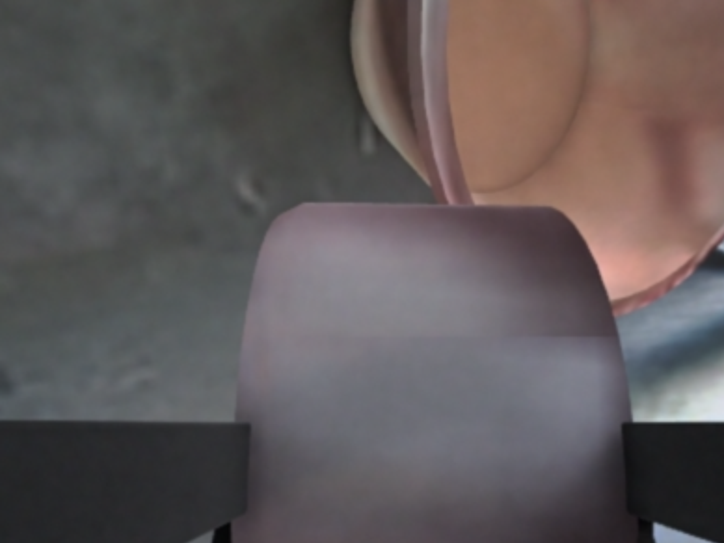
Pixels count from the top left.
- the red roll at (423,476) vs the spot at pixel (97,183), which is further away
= spot at pixel (97,183)
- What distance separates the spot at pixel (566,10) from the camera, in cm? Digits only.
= 36.2
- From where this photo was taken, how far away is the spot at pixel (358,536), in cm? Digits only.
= 5.5
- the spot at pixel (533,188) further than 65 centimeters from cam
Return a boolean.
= false
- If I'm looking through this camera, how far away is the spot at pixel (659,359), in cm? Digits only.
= 37.0
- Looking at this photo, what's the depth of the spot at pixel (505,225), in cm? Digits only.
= 7.6
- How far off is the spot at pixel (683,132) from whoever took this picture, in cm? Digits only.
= 33.5
